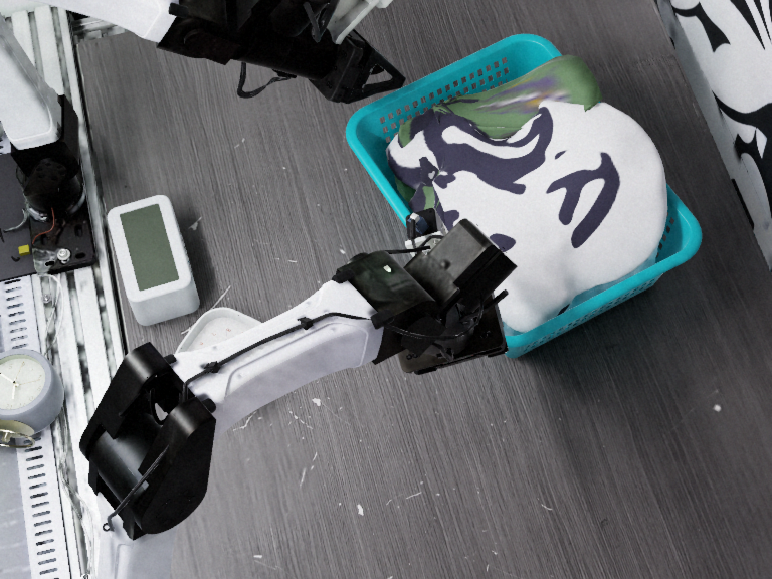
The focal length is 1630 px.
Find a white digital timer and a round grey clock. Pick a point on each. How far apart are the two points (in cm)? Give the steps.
White digital timer: pixel (157, 243), depth ~ 181.3 cm
Round grey clock: pixel (38, 399), depth ~ 172.0 cm
Difference across the image ~ 20.1 cm
Depth difference = 181.3 - 172.0 = 9.3 cm
Distance = sqrt(difference across the image**2 + depth difference**2) = sqrt(20.1**2 + 9.3**2) = 22.1 cm
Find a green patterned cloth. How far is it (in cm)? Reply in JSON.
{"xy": [571, 75], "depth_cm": 178.2}
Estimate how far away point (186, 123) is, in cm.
197.3
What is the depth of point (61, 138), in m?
1.77
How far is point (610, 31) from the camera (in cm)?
199.3
